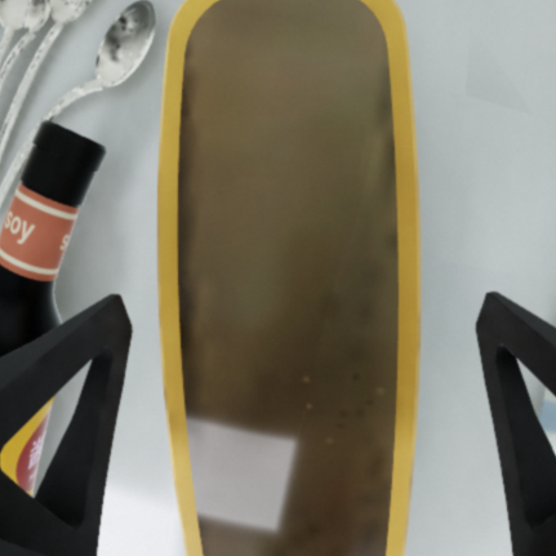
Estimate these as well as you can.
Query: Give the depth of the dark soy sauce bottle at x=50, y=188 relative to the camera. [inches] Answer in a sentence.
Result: The dark soy sauce bottle at x=50, y=188 sits 5.6 in from the camera.
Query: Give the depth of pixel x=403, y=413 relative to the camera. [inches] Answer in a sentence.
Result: Pixel x=403, y=413 sits 4.3 in from the camera.
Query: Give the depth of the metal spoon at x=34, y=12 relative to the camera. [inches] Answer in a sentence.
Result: The metal spoon at x=34, y=12 sits 6.8 in from the camera.
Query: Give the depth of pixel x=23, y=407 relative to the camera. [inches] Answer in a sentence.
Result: Pixel x=23, y=407 sits 2.7 in from the camera.
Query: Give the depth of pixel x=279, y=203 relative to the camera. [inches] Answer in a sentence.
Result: Pixel x=279, y=203 sits 4.2 in from the camera.
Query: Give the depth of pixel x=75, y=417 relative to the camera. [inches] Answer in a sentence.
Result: Pixel x=75, y=417 sits 3.8 in from the camera.
